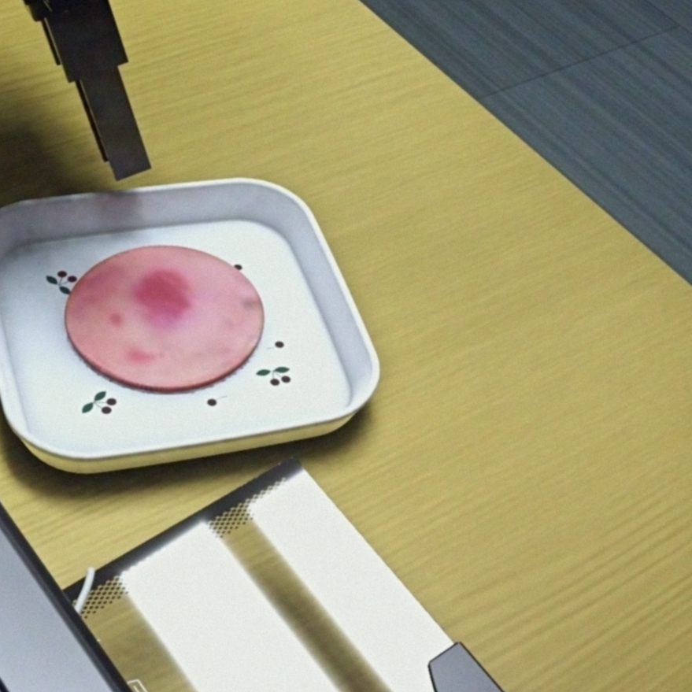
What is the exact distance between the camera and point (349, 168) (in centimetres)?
66.4

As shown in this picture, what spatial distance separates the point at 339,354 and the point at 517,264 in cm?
11.3

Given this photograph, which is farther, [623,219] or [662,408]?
[623,219]

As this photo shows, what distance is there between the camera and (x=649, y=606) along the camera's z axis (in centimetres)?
50.9

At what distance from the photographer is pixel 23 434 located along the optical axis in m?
0.495

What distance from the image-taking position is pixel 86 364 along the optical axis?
54.6 centimetres

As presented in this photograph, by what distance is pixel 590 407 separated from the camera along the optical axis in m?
0.576

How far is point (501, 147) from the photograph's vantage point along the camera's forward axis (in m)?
0.693

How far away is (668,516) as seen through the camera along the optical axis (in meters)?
0.541

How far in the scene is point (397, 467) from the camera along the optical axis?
1.768 feet

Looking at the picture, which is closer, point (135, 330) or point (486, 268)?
point (135, 330)

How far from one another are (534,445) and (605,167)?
144.9 cm

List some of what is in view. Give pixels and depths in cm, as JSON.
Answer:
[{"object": "white square dish", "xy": [20, 246], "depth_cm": 58.6}, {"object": "pink ham slice", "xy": [192, 323], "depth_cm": 56.5}]

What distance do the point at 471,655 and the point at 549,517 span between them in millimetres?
122

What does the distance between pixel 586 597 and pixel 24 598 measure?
0.989 ft

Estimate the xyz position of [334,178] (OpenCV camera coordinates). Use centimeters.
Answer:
(-0.6, -8.1, 65.7)

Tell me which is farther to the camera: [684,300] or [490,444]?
[684,300]

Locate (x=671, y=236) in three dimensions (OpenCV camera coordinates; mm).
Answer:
(443, -149, 1858)
